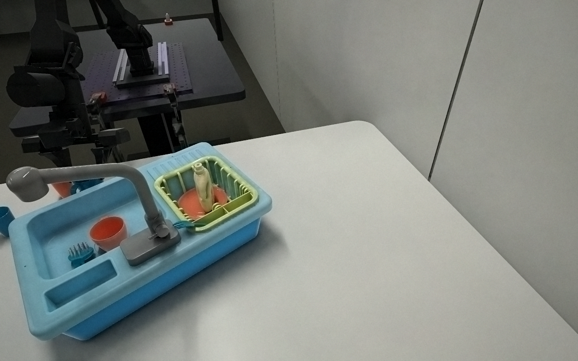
Question: Is the distance from the camera to pixel 307,106 smaller than the distance from the camera to the yellow green dish basket at 221,215? Reply YES or NO.
Answer: NO

Question: Is the distance from the camera to the pale bottle at 205,182 smaller than the distance from the camera to the grey toy tap at 135,253? Reply YES or NO.
Answer: NO

Question: Is the distance from the camera to pixel 422,49 smaller than the distance from the camera to the blue utensil at 78,255? Reply YES or NO.
Answer: NO

Question: Is the distance from the camera to pixel 277,111 smaller than the distance from the camera to pixel 277,298? Reply YES or NO.
Answer: NO

Question: Is the distance from the camera to pixel 521,82 smaller than the distance from the camera to pixel 134,210? Reply YES or NO.
Answer: YES

Question: If I drew a straight line from the pale bottle at 205,182 to the yellow green dish basket at 221,215, how long would it be, in centimetres?
Answer: 7.0 cm

Question: Can you tell how far pixel 510,31 is from the camera, in centimetres?
Answer: 50.0 cm

Question: How far off is the grey toy tap at 135,253 from the blue utensil at 78,255, in centimetres?
Answer: 15.3 cm

